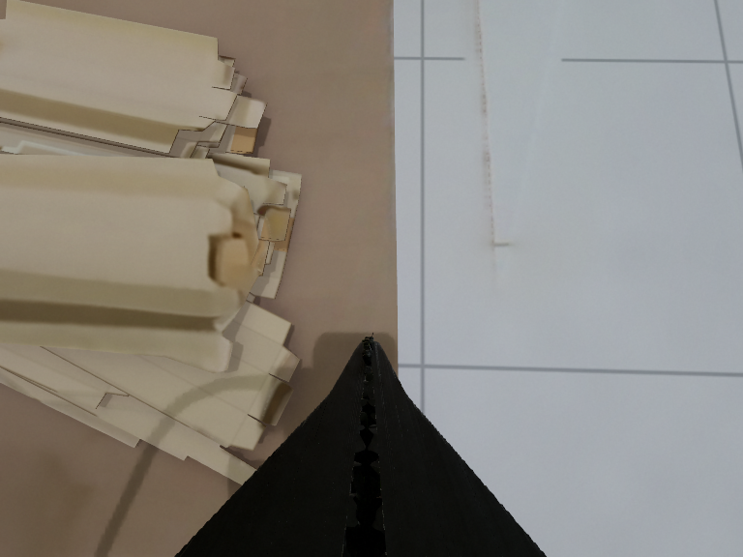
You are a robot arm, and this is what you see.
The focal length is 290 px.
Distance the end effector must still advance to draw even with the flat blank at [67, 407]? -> ~0.025 metres
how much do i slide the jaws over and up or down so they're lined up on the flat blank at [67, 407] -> Left 0.161 metres / down 0.065 metres
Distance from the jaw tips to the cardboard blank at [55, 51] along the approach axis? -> ~0.141 metres
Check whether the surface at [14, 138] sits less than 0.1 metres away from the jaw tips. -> No
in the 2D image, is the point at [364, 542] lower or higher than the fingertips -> Lower
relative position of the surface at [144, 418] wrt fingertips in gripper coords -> Left 0.117 metres / down 0.066 metres / forward 0.020 metres
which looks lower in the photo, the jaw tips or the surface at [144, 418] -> The surface at [144, 418]
